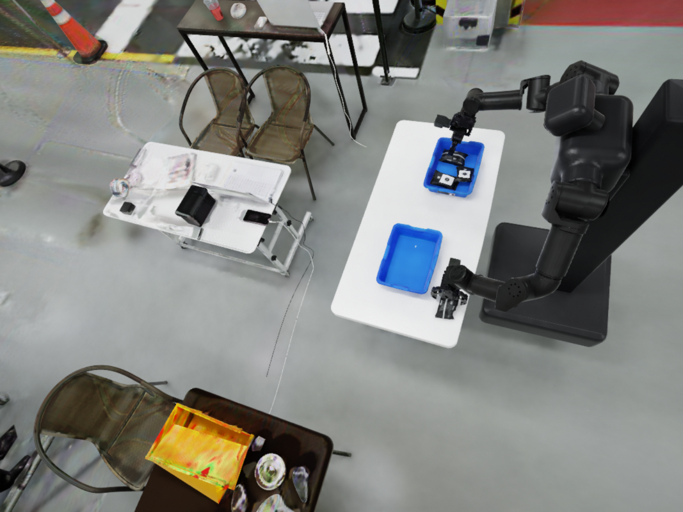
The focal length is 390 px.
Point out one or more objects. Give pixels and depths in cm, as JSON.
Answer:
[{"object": "blue bin", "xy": [401, 253], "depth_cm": 187.3}, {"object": "table", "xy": [217, 223], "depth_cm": 228.1}, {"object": "orange bin", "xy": [187, 456], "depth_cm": 158.9}]

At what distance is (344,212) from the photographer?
9.706ft

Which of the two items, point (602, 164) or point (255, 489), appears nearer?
point (602, 164)

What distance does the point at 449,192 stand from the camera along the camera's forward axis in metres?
1.879

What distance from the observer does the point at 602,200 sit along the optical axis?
1.020m

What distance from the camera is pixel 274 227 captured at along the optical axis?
304.2 cm

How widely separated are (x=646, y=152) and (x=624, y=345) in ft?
5.217

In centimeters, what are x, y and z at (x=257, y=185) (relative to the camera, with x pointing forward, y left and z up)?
(231.8, 50.3, 41.8)

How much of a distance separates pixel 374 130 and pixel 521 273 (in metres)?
1.779

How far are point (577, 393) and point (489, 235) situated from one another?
3.526ft

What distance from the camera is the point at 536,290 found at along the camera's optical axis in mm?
1164

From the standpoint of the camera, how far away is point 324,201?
9.977ft

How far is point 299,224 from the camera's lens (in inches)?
118.23

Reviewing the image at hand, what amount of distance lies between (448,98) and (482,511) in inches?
114.31

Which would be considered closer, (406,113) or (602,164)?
(602,164)

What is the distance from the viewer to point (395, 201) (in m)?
2.006

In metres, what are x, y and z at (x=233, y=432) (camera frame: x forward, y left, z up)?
(1.717, 0.476, -0.776)
